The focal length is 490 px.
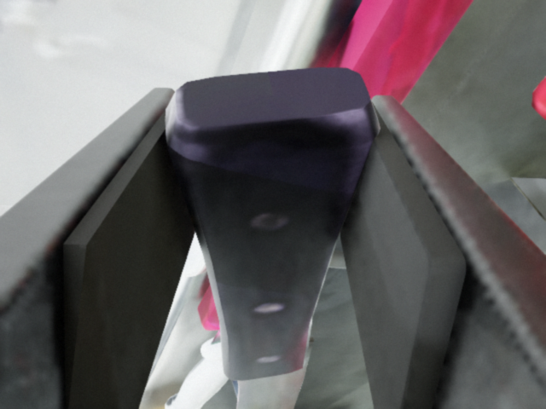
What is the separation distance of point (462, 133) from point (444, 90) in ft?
0.157

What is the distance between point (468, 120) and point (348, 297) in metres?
0.212

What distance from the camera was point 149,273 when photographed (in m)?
0.064

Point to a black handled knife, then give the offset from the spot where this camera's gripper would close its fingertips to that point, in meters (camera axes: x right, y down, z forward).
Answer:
[259, 182], offset (-0.001, 0.003, -0.023)

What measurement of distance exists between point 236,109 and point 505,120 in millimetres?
290

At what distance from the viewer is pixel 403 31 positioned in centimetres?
20.0

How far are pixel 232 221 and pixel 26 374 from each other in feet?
0.141

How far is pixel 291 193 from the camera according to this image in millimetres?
74

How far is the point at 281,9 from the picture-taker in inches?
8.37

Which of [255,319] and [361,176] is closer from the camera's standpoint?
[361,176]

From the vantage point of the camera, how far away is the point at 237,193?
0.234 feet

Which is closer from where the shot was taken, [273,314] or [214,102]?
[214,102]

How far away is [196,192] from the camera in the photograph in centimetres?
7.1

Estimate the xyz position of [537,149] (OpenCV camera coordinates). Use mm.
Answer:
(188, -39, 350)

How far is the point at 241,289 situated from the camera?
3.84 inches

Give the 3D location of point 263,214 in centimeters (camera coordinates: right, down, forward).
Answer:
(-0.2, 0.2, 7.7)

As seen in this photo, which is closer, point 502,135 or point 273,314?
point 273,314

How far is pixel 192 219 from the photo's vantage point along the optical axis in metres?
0.079
